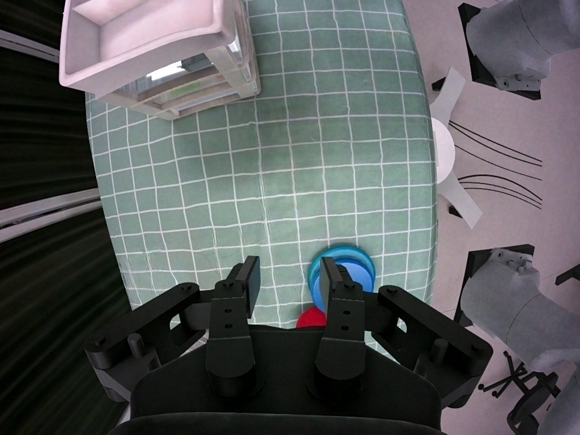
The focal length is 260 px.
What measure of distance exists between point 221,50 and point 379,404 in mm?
259

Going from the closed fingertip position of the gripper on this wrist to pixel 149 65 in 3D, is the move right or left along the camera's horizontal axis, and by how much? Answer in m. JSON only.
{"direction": "left", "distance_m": 0.125}

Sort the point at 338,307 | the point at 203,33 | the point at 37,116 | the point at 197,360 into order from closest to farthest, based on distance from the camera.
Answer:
the point at 197,360, the point at 338,307, the point at 203,33, the point at 37,116

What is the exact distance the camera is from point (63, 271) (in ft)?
1.551

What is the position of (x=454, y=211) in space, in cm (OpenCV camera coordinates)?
(79.3, -2.9, 107.2)

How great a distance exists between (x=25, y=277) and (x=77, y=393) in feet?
0.927

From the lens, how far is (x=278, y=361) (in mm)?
65

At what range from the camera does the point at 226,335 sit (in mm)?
68

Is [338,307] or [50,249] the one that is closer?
[338,307]

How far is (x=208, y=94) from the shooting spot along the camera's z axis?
1.014ft

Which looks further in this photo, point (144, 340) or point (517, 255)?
point (517, 255)

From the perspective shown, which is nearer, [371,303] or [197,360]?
[197,360]

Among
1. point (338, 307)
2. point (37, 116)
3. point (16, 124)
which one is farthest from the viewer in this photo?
point (37, 116)

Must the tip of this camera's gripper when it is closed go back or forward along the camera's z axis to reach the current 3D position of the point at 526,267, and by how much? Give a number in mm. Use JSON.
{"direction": "forward", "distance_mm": 202}

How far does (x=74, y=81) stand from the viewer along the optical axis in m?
0.142

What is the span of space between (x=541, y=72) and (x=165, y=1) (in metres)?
0.594

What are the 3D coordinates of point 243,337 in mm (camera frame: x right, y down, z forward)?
(-13, 33, 64)

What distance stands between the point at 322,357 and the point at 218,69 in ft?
0.909

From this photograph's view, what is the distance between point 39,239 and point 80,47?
57.2cm

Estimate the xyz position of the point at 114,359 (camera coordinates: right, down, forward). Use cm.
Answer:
(-5.6, 4.6, 6.0)

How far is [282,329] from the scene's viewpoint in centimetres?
8.2

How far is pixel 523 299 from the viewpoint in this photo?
28.6 cm

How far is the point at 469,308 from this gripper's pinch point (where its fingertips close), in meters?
0.456

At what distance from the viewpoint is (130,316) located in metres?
0.078

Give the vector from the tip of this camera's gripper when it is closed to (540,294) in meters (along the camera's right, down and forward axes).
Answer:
(0.421, 0.095, 0.124)

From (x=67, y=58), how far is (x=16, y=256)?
53.9 centimetres

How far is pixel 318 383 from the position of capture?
52 mm
